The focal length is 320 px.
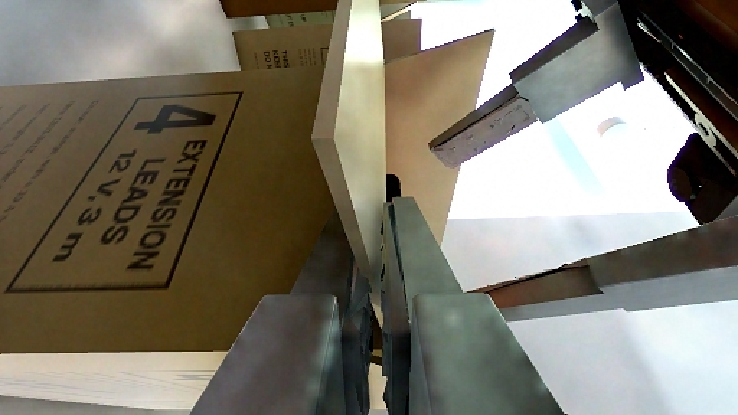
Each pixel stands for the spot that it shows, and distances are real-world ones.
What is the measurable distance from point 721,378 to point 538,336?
197mm

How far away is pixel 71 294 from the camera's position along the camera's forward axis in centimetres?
8.1

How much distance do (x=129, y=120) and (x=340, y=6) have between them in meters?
0.12

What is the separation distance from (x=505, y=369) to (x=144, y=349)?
81 mm

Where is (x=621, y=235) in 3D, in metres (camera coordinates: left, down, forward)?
(-0.403, 0.045, 0.506)

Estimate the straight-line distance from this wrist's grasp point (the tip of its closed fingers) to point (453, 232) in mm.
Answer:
484

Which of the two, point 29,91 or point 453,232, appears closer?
point 29,91

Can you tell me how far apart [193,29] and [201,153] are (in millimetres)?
314

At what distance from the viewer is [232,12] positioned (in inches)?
15.88

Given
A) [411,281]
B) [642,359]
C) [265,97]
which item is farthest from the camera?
[642,359]

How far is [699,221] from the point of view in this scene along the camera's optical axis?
0.343 ft

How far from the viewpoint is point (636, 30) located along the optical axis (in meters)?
0.12

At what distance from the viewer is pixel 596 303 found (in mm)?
78

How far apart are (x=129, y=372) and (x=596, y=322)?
1.662 feet

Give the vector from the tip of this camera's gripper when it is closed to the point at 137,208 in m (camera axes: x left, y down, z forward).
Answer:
(0.072, -0.005, 0.025)

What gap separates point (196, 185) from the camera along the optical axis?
10.0cm

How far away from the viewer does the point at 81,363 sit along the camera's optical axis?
0.08m

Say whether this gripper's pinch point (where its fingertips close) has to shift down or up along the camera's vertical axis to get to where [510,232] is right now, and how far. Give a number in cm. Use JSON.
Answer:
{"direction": "down", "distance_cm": 3.6}

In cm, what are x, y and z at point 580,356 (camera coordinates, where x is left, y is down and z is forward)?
(-26.3, 18.6, 39.6)

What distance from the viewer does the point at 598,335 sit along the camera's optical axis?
0.41 metres

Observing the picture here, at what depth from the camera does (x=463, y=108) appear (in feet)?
0.57

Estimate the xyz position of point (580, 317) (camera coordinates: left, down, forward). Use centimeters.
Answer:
(-28.4, 14.8, 42.7)

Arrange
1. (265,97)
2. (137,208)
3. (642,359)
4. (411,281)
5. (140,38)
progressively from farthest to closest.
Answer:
(642,359) > (140,38) > (265,97) > (137,208) > (411,281)

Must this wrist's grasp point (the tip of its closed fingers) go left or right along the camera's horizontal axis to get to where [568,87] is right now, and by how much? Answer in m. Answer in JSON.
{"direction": "right", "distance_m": 0.068}

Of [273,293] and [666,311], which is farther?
[666,311]

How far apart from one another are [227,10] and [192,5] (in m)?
0.07

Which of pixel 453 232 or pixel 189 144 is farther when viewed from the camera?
pixel 453 232
